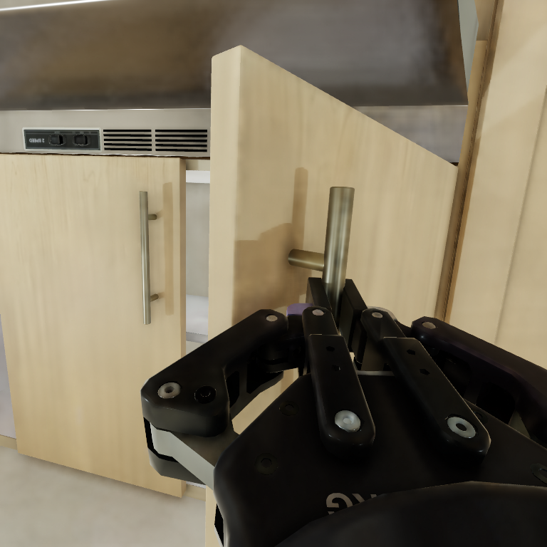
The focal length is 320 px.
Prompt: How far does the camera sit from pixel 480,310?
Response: 16.1 in

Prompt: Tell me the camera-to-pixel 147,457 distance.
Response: 23.1 in

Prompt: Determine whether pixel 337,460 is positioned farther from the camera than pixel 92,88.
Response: nope

